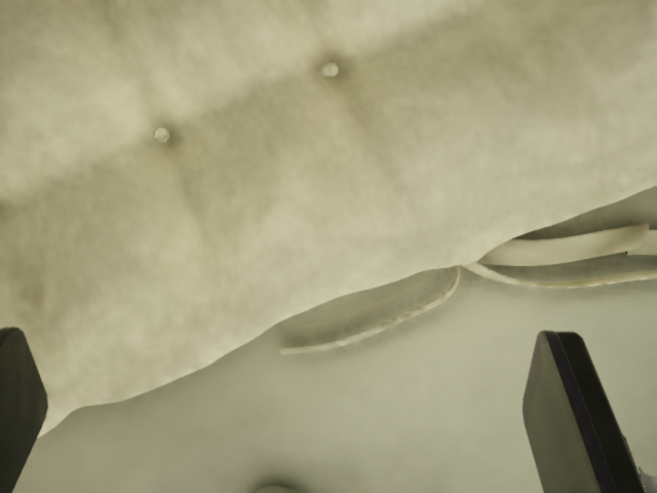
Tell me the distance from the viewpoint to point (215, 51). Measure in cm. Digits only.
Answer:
20.1
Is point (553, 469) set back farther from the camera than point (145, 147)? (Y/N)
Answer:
N
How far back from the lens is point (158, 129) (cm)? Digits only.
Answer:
20.6
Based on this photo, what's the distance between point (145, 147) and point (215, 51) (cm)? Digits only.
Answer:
4.0
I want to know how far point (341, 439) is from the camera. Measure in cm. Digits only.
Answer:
28.9
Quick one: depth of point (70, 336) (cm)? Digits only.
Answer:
20.9
